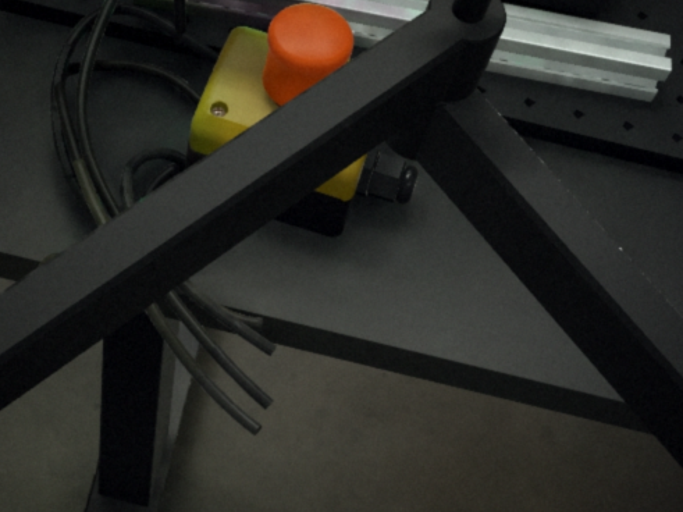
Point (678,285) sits 32.7 inches from the camera.
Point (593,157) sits 34.1 inches from the camera.
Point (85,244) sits 16.9 inches from the camera.
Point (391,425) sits 69.1 inches from the camera.
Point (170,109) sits 33.4 inches from the camera.
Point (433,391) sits 70.2 inches from the camera.
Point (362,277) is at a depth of 31.8 inches.
